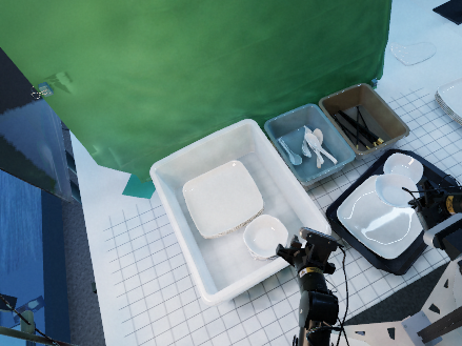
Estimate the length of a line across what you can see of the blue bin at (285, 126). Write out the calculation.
Physical span ~ 29.6 cm
Edges: (289, 110), (331, 174)
Apparent span = sqrt((331 - 289)**2 + (174 - 110)**2) = 77 px
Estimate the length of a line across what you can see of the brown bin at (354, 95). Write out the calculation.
Physical span ~ 29.3 cm
Edges: (344, 88), (386, 148)
Apparent span = sqrt((386 - 344)**2 + (148 - 88)**2) = 73 px
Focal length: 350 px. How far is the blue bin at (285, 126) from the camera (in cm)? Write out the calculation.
Distance from the camera = focal length * physical span / apparent span = 350 * 29.6 / 77 = 134.5 cm
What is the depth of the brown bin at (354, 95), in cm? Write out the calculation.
Distance from the camera = focal length * physical span / apparent span = 350 * 29.3 / 73 = 140.5 cm
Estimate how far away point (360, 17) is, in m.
1.207
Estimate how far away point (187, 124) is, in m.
1.211
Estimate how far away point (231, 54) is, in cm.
107.5
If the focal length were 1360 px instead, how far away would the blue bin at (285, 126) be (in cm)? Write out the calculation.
Distance from the camera = focal length * physical span / apparent span = 1360 * 29.6 / 77 = 522.8 cm
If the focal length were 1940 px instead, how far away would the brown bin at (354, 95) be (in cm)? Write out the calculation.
Distance from the camera = focal length * physical span / apparent span = 1940 * 29.3 / 73 = 778.7 cm
